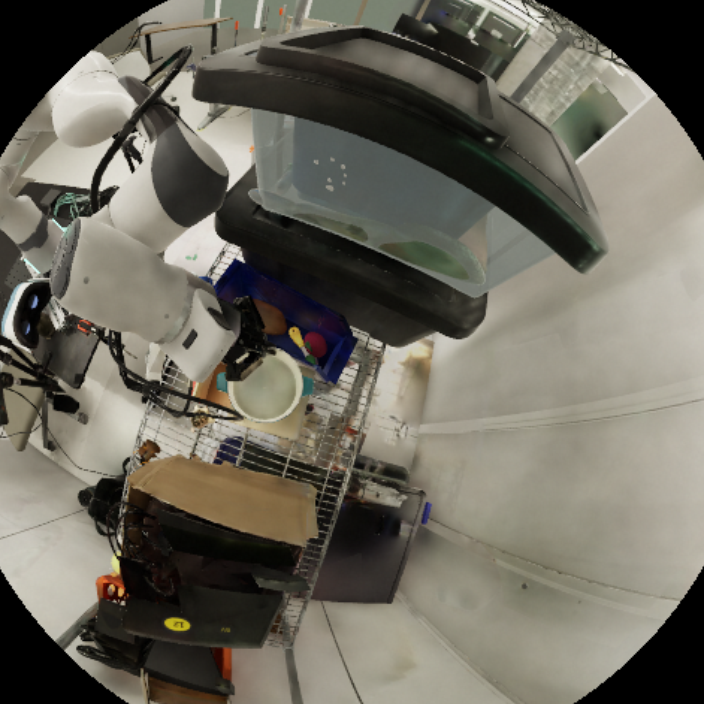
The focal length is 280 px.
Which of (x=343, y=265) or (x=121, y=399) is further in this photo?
(x=121, y=399)

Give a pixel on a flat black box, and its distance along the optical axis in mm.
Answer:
(250, 612), 293 mm

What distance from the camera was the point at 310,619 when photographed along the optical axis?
65.4 centimetres

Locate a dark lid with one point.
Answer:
(529, 195)

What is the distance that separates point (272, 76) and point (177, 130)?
0.336 feet

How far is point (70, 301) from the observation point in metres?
0.140

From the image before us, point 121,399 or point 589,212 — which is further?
point 121,399

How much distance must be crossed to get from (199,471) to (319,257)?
48.9cm

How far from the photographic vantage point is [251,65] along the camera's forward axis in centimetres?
16.4

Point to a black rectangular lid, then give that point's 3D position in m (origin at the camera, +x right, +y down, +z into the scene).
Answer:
[459, 106], at (0.096, -0.221, 0.171)

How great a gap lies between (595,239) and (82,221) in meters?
0.481

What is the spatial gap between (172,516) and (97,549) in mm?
792

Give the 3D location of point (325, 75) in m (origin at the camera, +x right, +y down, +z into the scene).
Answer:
(-0.025, -0.263, 0.173)

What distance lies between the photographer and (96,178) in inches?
6.67

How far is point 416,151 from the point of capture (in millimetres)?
205

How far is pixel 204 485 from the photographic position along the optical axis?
0.447 meters

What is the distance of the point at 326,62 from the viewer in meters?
0.160

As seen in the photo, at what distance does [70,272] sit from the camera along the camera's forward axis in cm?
12.9

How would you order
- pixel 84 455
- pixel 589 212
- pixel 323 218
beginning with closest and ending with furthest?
pixel 589 212, pixel 323 218, pixel 84 455

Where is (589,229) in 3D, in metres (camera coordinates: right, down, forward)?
(0.258, -0.137, 0.208)
